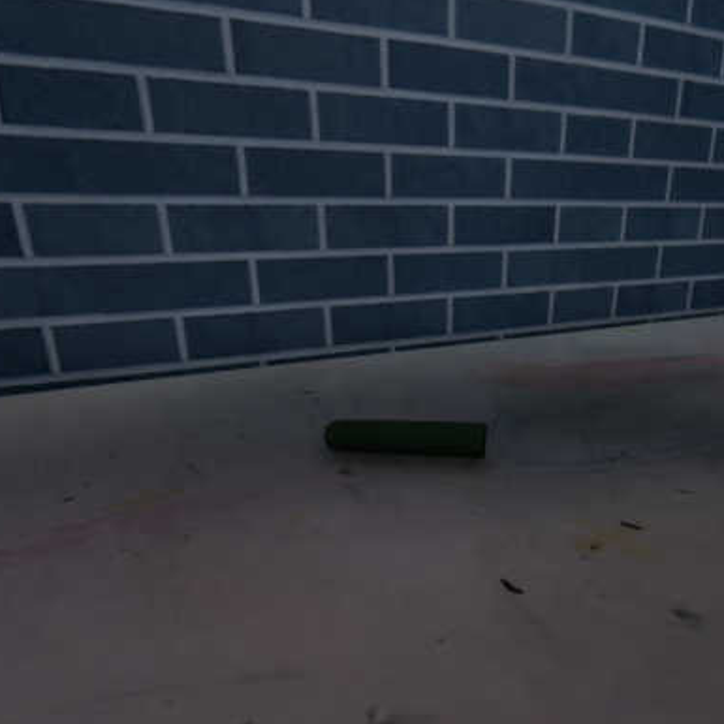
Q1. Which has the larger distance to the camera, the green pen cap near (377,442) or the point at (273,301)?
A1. point at (273,301)

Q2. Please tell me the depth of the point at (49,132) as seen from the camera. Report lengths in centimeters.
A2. 35.5

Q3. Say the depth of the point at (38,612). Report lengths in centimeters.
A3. 9.6

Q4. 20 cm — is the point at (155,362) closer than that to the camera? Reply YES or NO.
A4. NO

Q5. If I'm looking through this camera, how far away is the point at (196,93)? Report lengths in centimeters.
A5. 38.6

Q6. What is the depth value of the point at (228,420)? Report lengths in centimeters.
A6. 24.1

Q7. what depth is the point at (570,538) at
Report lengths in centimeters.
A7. 11.3

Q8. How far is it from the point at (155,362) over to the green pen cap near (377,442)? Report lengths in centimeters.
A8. 28.1

